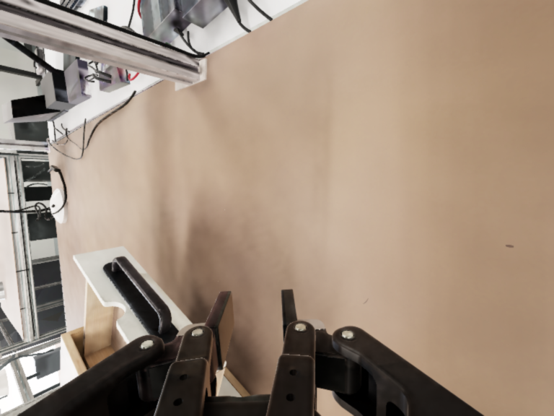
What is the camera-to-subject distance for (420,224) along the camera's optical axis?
0.971ft

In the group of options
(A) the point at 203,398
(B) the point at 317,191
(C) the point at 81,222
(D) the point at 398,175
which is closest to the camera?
(A) the point at 203,398

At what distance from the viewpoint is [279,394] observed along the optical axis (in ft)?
0.24

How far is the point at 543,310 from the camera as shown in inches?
9.44

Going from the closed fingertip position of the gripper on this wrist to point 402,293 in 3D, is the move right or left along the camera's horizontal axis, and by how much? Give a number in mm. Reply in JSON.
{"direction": "right", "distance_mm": 156}

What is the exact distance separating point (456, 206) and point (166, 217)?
570 mm

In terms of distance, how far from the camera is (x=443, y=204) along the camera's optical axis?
0.920 ft

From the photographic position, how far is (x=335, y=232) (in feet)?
1.19

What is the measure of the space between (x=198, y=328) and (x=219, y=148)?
1.379 ft

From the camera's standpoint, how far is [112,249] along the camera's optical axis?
0.50m

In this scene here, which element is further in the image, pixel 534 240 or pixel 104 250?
pixel 104 250

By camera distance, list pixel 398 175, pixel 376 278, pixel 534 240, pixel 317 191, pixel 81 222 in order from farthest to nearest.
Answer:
1. pixel 81 222
2. pixel 317 191
3. pixel 376 278
4. pixel 398 175
5. pixel 534 240

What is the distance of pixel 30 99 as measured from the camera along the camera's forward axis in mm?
973

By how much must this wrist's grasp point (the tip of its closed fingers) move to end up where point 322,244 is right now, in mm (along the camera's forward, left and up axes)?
(218, -73, 6)

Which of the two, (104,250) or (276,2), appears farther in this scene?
(104,250)

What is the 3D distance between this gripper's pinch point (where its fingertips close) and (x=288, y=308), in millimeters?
31

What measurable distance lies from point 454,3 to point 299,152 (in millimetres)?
221

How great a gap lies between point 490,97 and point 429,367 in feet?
0.93

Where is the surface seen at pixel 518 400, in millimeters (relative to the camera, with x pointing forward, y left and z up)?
(256, -227, -181)

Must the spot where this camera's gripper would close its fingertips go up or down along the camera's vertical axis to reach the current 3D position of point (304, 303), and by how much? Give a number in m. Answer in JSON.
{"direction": "down", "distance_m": 0.085}

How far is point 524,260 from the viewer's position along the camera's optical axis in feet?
0.80

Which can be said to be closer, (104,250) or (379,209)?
(379,209)

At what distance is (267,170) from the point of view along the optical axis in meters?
0.43

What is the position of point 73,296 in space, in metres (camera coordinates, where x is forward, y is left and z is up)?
(1.203, 0.898, -0.391)

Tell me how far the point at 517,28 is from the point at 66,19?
0.50 meters

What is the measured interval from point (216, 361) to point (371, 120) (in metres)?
0.30

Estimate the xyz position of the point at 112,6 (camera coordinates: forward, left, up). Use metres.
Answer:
(0.724, 0.437, 0.537)
